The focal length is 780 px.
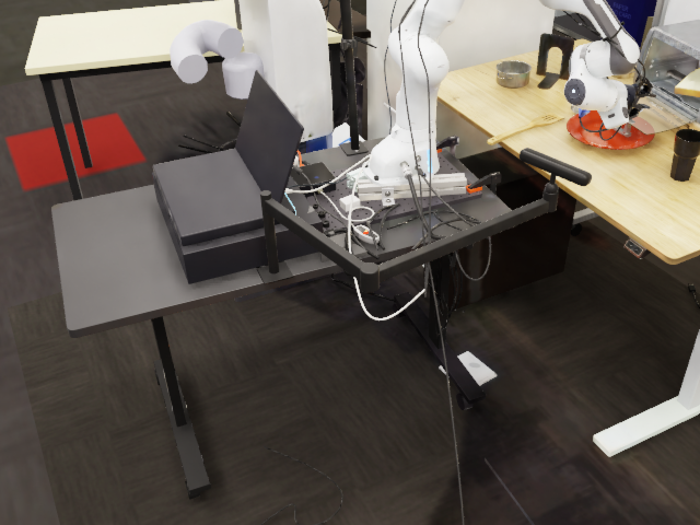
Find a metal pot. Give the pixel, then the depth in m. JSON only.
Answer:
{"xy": [505, 74], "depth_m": 2.626}

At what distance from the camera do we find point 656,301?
9.764 feet

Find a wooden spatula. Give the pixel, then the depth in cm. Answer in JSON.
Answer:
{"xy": [548, 119], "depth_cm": 244.2}

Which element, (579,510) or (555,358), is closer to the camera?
(579,510)

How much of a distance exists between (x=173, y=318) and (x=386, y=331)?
0.828 meters

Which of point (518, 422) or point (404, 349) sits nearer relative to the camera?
point (518, 422)

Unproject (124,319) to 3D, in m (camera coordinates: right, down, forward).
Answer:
(-0.531, 0.135, 1.825)

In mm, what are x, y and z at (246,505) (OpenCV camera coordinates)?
(-302, 710, 2265)

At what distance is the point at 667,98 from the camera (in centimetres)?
237.1

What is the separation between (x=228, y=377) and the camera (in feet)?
8.906

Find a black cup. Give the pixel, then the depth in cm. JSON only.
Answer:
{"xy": [690, 140], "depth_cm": 212.1}

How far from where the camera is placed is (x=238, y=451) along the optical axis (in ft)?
7.991

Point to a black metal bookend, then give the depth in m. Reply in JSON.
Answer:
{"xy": [548, 82], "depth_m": 2.678}

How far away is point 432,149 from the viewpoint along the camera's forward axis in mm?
2168

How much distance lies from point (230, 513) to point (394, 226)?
0.957 meters

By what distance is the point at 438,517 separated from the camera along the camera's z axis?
2217 millimetres

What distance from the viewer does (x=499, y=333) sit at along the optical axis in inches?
112.50

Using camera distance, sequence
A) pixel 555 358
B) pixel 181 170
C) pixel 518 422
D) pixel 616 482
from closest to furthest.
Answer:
pixel 181 170
pixel 616 482
pixel 518 422
pixel 555 358

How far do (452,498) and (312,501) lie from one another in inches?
16.13

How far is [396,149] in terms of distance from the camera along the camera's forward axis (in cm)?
215.0

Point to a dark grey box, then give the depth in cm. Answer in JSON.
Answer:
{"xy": [191, 199], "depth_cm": 200.1}

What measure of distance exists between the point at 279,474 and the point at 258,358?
543 millimetres
